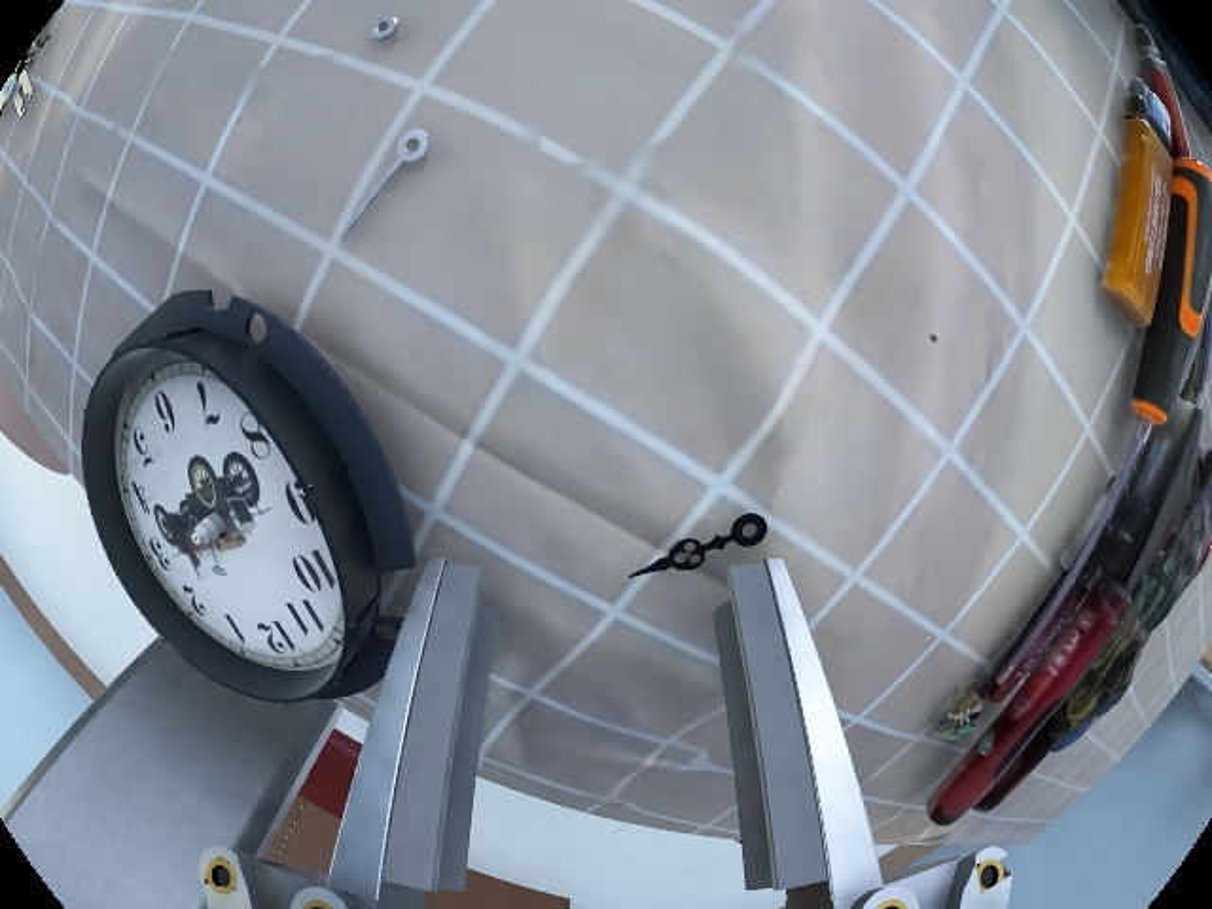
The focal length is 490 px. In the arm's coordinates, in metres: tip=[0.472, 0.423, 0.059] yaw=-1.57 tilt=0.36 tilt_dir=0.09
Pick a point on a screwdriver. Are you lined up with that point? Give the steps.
Screwdriver: at (1154, 404)
Where the gripper would land: (607, 540)
Offset right in the picture ≈ 0.176 m
Offset up in the picture ≈ 0.047 m
Picture right, in the arm's axes = (cos(yaw), sin(yaw)) = (cos(-1.57), sin(-1.57)) = (0.001, -1.000)
Picture up, in the arm's axes = (-sin(yaw), cos(yaw)) = (1.000, 0.001)
Move = offset right · picture right + offset up · picture up = 0.176 · (0.001, -1.000) + 0.047 · (1.000, 0.001) = (0.047, -0.176) m
New position = tip + move = (0.472, 0.423) + (0.047, -0.176) = (0.519, 0.247) m
Length of the move = √(0.047² + (-0.176)²) = 0.182 m
Lined up (within 0.02 m)? 0.182 ≥ 0.02, so no
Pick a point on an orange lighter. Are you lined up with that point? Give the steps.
Orange lighter: at (1129, 300)
Where the gripper would land: (607, 540)
Offset right in the picture ≈ 0.157 m
Offset up in the picture ≈ 0.077 m
Picture right, in the arm's axes = (cos(yaw), sin(yaw)) = (cos(-1.57), sin(-1.57)) = (0.001, -1.000)
Picture up, in the arm's axes = (-sin(yaw), cos(yaw)) = (1.000, 0.001)
Move = offset right · picture right + offset up · picture up = 0.157 · (0.001, -1.000) + 0.077 · (1.000, 0.001) = (0.077, -0.157) m
New position = tip + move = (0.472, 0.423) + (0.077, -0.157) = (0.549, 0.266) m
Length of the move = √(0.077² + (-0.157)²) = 0.175 m
Lined up (within 0.02 m)? 0.175 ≥ 0.02, so no
